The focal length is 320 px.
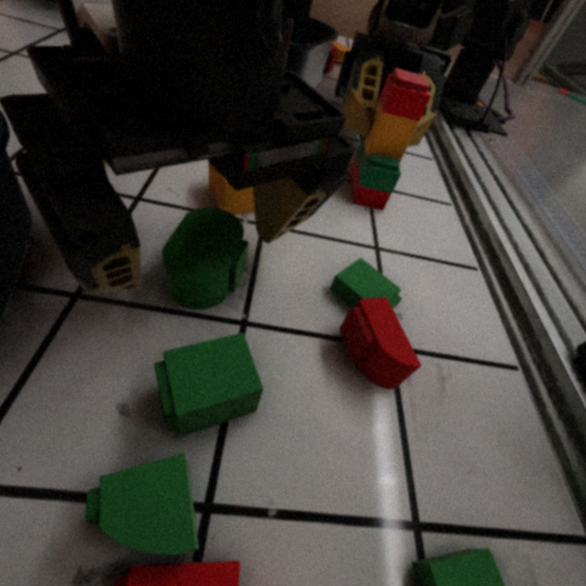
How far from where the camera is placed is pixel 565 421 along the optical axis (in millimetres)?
226

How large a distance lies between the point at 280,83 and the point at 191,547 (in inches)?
6.58

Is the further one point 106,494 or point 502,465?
point 502,465

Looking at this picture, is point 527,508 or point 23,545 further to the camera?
point 527,508

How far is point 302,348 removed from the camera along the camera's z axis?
0.649 ft

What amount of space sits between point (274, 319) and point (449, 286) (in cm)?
15.6

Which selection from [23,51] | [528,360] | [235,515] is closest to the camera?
[235,515]

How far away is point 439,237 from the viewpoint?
0.307 metres

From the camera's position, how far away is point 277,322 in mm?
207

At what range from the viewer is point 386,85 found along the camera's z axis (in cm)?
26.9

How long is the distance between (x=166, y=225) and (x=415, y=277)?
20.2 centimetres

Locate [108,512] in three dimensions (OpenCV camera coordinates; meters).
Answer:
(-0.063, 0.075, 0.105)

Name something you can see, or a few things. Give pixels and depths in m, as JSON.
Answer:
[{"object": "green curved toy brick", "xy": [146, 507], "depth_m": 0.108}, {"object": "long red toy brick", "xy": [373, 200], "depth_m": 0.307}, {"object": "green round toy brick", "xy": [202, 284], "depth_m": 0.183}]

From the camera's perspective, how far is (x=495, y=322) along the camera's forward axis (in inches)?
9.76

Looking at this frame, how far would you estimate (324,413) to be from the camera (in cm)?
17.4

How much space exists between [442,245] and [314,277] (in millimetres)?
142

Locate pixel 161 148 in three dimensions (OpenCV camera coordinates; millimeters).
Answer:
(-42, -46, 105)

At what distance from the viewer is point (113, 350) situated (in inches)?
6.86
